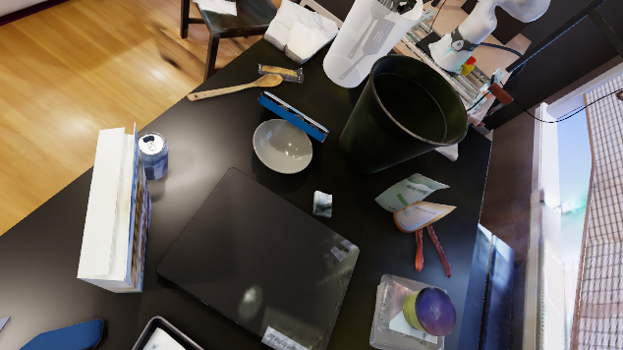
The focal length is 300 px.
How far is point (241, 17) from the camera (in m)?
1.536
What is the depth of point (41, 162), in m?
1.310
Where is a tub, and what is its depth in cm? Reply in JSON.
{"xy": [408, 305], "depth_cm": 66.0}
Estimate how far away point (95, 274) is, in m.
0.333
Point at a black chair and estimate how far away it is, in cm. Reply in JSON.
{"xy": [254, 13], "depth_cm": 159.0}
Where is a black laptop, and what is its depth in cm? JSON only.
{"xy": [244, 274], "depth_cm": 63.4}
